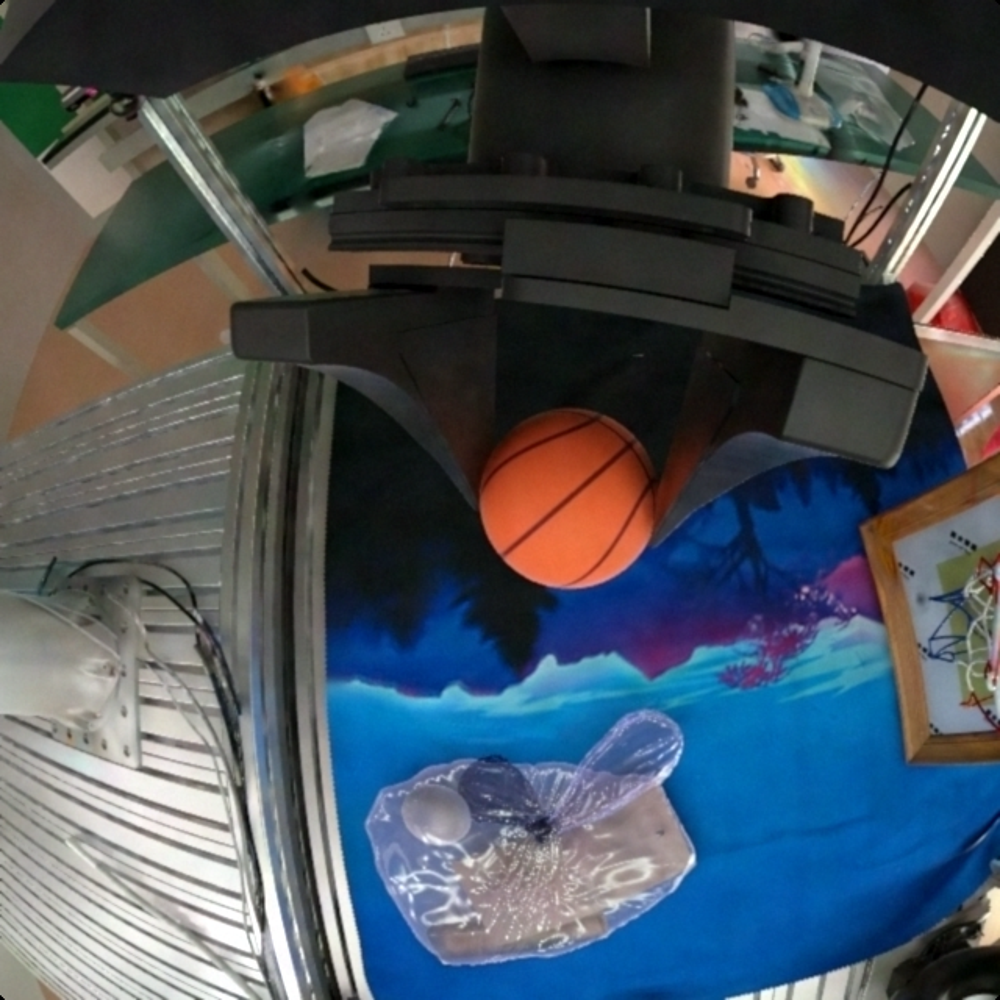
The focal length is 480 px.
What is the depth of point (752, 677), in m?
0.382
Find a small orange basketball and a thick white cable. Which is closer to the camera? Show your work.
Small orange basketball: pixel (566, 488), depth ≈ 13.9 cm
Thick white cable: pixel (146, 903), depth ≈ 30.1 cm
Depths: 13.9 < 30.1
Closer to the camera: small orange basketball
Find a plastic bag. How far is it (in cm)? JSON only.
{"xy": [471, 866], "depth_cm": 31.8}
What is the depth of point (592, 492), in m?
0.139
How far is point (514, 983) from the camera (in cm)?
31.6
